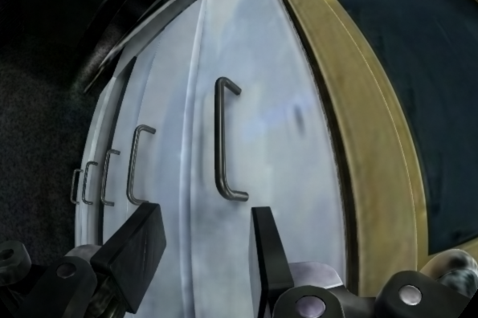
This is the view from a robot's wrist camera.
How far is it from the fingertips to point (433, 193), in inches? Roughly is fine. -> Estimated at 7 inches.
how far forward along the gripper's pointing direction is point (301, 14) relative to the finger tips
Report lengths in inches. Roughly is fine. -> Approximately 5 inches.
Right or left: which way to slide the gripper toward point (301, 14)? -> Pretty sure it's right.
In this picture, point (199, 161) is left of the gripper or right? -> Looks like left.
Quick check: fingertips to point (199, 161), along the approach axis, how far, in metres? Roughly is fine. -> About 0.13 metres.
